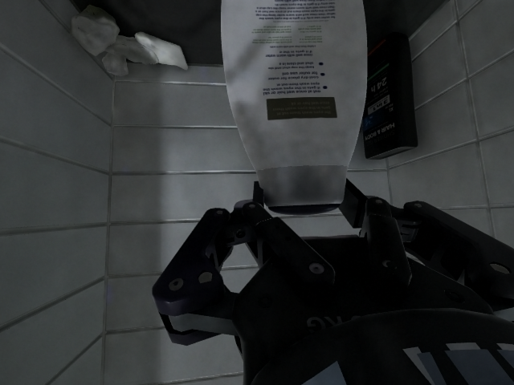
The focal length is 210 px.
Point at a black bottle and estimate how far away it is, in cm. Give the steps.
Position in the image: (385, 76)
Opposite edges: (383, 53), (391, 156)
Apparent size = √((391 − 383)² + (156 − 53)²) = 103 px
Real size ≈ 14.9 cm
Distance = focal length × real size / apparent size = 210 × 14.9 / 103 = 30.4 cm
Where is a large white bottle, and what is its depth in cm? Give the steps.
Position in the image: (299, 123)
Opposite edges: (226, 85), (367, 85)
Apparent size = 367 − 226 = 141 px
Real size ≈ 10.0 cm
Distance = focal length × real size / apparent size = 210 × 10.0 / 141 = 14.9 cm
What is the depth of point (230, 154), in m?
0.335
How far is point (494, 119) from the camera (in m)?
0.216
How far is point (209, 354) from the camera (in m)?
0.298
